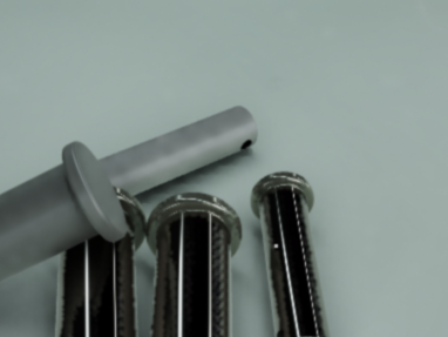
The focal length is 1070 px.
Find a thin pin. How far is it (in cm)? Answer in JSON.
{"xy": [238, 134], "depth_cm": 33.1}
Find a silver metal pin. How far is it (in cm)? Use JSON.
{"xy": [287, 204], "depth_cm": 29.2}
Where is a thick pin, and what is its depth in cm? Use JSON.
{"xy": [81, 209], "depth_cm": 25.5}
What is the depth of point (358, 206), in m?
0.319
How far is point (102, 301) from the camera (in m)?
0.252
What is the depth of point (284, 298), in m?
0.266
